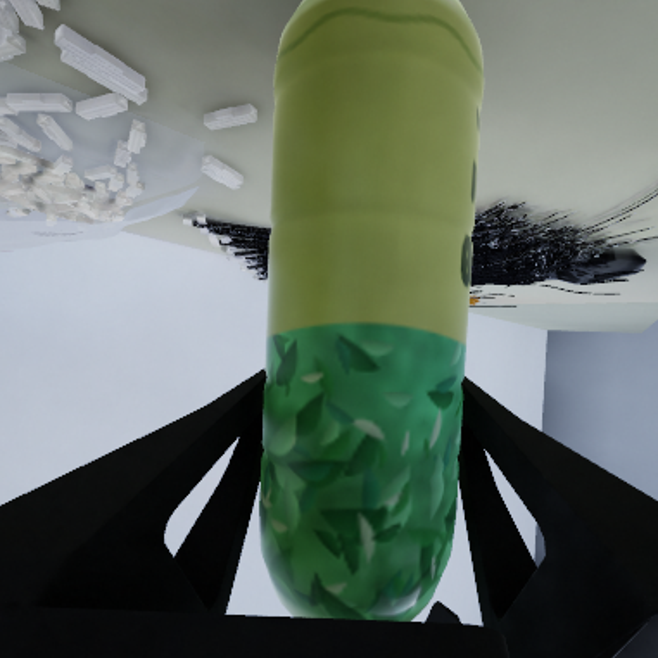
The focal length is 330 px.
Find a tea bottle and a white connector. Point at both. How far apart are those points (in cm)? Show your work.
Tea bottle: pixel (329, 515), depth ≈ 8.0 cm
White connector: pixel (215, 120), depth ≈ 17.3 cm
Difference in the image plane ≈ 16.9 cm
Depth difference = 17.3 - 8.0 = 9.3 cm
Distance = √(difference in the image plane² + depth difference²) = √(16.9² + 9.3²) = 19.3 cm
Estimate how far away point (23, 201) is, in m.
0.273
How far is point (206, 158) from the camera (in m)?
0.219
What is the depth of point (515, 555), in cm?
8.6
